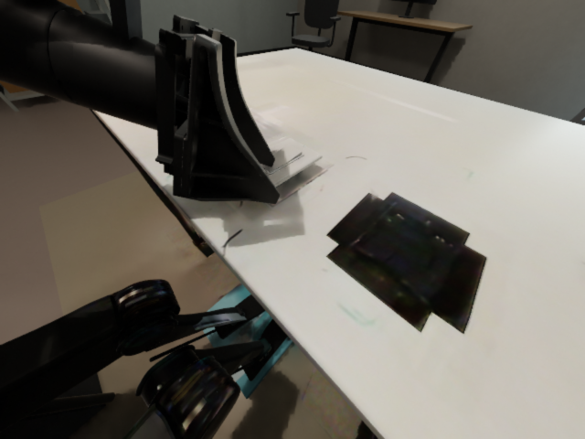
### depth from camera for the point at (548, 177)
0.315 m

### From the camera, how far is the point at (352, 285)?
0.184 m

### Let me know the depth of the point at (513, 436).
0.126 m

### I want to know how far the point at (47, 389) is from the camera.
0.316 m

